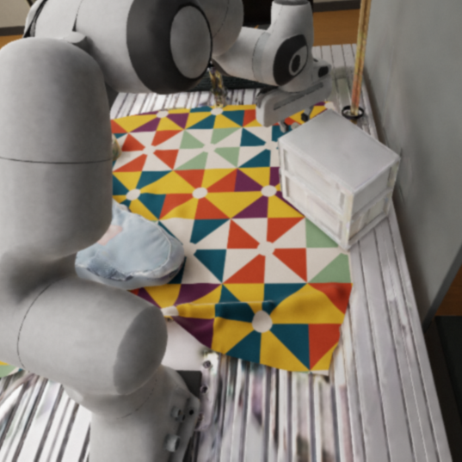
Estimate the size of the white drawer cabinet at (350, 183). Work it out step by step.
Actual size ≈ 31.7 cm
Edges: (289, 131), (387, 215)
Size in pixels = √((387 - 289)² + (215 - 131)²) = 129 px
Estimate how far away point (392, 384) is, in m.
0.709
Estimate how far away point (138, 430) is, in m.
0.577
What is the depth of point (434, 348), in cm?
85.6
